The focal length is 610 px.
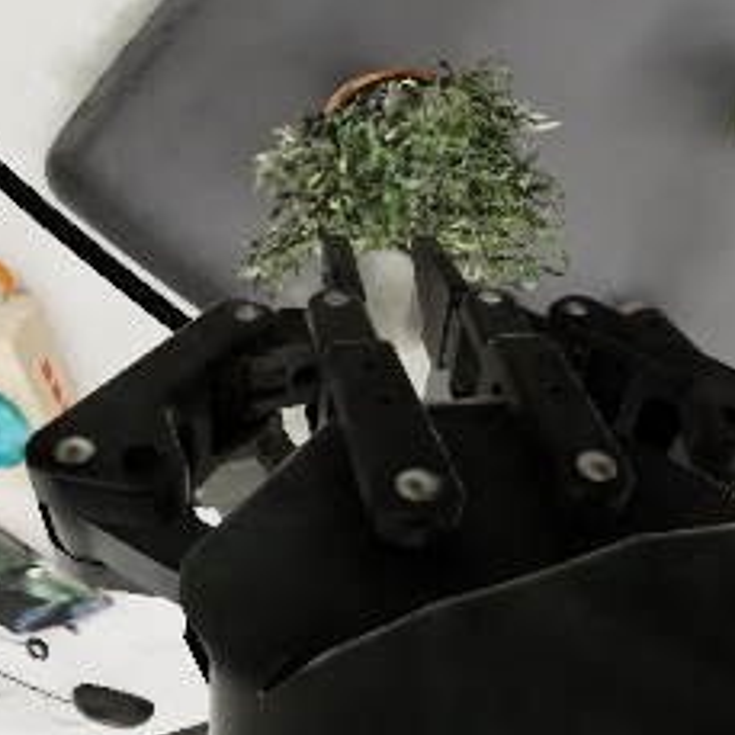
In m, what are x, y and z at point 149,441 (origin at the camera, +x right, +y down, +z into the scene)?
(-0.030, 0.012, 0.084)

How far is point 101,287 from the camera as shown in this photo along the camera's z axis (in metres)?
0.385

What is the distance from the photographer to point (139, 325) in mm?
407

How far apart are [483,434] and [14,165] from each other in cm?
34.8

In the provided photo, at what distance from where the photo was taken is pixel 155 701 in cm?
77.3

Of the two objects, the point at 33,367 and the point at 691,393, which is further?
the point at 33,367

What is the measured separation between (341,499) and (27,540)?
582 mm

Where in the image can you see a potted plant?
(386,194)

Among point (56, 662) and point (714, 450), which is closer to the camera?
point (714, 450)

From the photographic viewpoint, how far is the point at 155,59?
0.965ft

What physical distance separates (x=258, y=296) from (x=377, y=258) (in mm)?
256

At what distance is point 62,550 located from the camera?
8.6 cm

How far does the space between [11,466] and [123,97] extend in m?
0.269

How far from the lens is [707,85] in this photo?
14.15 inches

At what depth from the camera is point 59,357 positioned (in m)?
0.405

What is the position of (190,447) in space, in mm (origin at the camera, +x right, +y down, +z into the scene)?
(-31, 15, 108)

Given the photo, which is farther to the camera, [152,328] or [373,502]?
[152,328]

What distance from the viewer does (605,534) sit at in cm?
7.9
